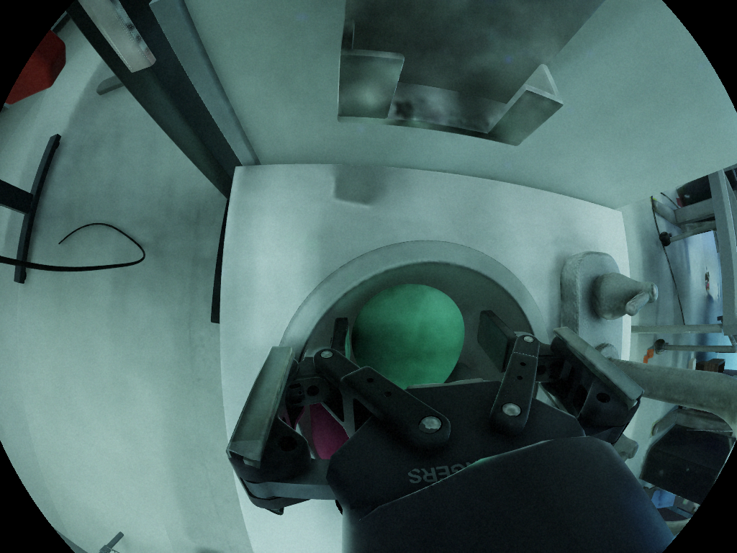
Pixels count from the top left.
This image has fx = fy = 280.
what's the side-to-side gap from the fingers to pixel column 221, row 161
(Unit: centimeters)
25.1 centimetres to the left
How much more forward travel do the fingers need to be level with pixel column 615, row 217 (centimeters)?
1.4 centimetres
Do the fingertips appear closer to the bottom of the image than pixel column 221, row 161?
yes
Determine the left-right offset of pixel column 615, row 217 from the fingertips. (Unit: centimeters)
17.9 centimetres to the right
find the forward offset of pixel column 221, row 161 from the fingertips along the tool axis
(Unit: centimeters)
25.1 centimetres
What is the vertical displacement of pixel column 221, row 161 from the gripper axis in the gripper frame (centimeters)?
14.1 centimetres up
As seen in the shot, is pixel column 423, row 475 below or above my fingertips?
below
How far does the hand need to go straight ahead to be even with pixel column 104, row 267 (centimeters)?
9.4 centimetres
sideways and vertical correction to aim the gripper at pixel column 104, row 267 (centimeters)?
37.3 centimetres to the left, 1.6 centimetres up
